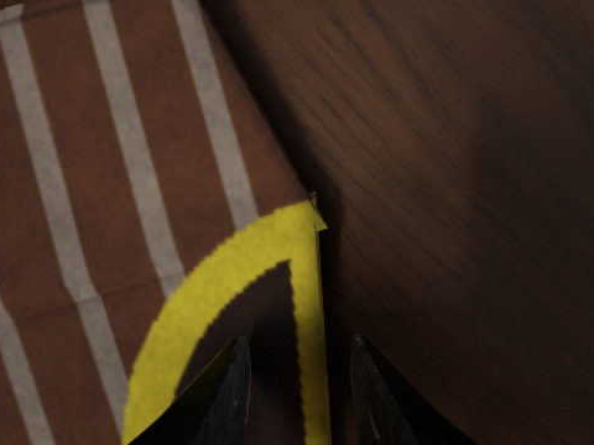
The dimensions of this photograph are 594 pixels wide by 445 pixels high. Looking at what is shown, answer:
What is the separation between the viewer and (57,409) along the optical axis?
0.306ft

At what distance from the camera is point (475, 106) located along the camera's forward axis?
10.7cm

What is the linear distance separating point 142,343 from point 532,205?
137 mm

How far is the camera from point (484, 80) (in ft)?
0.35

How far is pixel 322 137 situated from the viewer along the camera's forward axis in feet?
0.35

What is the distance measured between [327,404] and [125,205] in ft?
0.28

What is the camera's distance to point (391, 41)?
0.360ft

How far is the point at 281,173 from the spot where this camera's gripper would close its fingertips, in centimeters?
5.3

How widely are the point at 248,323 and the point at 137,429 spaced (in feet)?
0.15

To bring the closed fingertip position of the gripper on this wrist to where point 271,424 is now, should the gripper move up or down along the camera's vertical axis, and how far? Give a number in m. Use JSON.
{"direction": "down", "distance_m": 0.024}

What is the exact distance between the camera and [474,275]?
104mm

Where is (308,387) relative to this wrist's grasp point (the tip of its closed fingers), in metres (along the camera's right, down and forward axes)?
(0.003, 0.013, 0.006)

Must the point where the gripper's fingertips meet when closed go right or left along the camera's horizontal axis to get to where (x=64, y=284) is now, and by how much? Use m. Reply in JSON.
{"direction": "left", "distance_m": 0.068}

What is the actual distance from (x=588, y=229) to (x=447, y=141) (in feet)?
0.19

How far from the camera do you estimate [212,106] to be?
0.303 feet

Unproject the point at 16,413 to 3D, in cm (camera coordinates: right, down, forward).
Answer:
(-8.4, 5.8, 9.3)

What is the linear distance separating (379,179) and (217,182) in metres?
0.06

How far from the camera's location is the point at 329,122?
10.9 cm

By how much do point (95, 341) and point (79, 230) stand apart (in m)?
0.03

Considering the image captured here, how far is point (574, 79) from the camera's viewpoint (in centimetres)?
10.7

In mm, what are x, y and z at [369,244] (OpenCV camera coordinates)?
(26, 8, 106)

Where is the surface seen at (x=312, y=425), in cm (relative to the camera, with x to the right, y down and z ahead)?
(0.5, 6.3, 9.3)
